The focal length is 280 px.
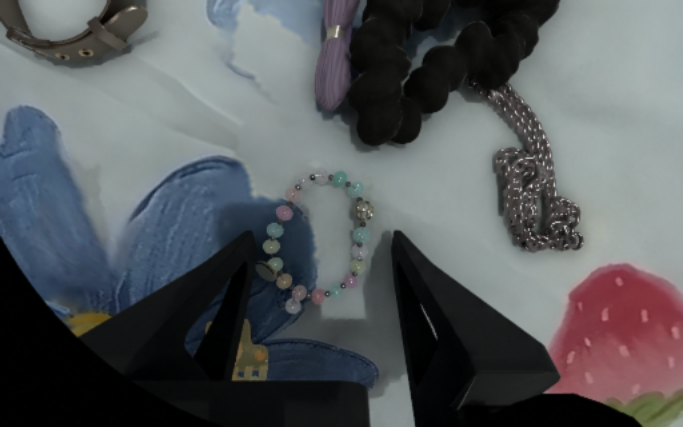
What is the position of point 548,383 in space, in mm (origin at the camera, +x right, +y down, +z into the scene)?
(47, 38, 62)

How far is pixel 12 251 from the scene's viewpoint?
0.138 m

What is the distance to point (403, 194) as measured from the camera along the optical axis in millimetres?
142

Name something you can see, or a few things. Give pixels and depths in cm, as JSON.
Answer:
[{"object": "wristwatch", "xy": [99, 39], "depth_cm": 11.6}, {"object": "translucent bead bracelet", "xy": [263, 267], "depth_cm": 13.9}, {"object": "purple hair accessory", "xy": [338, 32], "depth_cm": 11.3}, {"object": "black scrunchie", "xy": [392, 27], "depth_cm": 9.9}, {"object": "chain necklace", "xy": [522, 212], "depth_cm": 13.9}]

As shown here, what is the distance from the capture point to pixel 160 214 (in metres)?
0.133

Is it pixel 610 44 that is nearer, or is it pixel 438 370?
pixel 438 370

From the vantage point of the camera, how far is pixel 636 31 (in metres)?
0.123

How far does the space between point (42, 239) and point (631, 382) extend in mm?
338

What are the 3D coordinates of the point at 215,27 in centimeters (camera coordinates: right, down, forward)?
(-5.9, -8.7, 12.9)

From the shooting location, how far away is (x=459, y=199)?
0.145 metres

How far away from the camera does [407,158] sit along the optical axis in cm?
13.9

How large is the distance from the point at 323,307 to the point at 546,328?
0.123 meters

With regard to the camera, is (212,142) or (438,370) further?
(212,142)

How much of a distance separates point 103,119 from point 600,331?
285mm

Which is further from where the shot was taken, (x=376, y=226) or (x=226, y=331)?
(x=376, y=226)

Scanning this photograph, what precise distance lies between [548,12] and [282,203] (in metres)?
0.139

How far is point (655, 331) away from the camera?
0.539 ft

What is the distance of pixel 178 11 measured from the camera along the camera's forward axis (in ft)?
0.421
